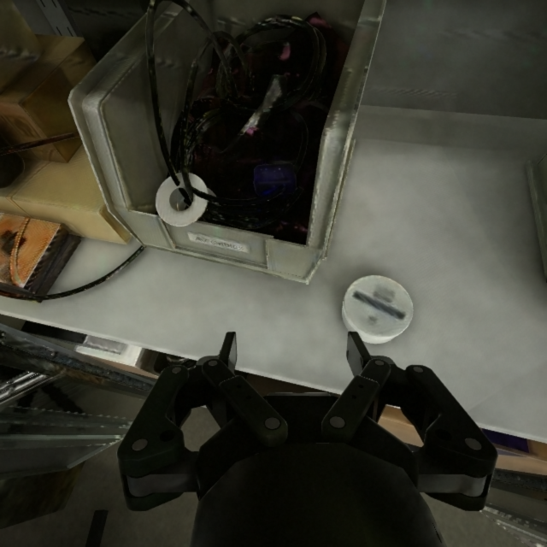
A straight line from the black cord located at column 10, row 296 to the spot at pixel column 319, row 11 would be 17.1 in long.
The spot at pixel column 264, row 479 lies at a distance from the small white spool located at column 170, row 207 of about 9.8 in.
Between the spot at pixel column 321, row 485 and the spot at pixel column 287, row 257, the distance is 8.2 in.
Straight-line distance, the spot at pixel column 268, row 125 to the spot at pixel column 339, row 481: 12.2 in.
The small white spool located at column 170, row 207 appears at a camera distance of 11.0 in.
In this photo, of the black cord located at column 10, row 296 and the spot at pixel column 339, row 481, the one closer to the camera is the spot at pixel column 339, row 481.
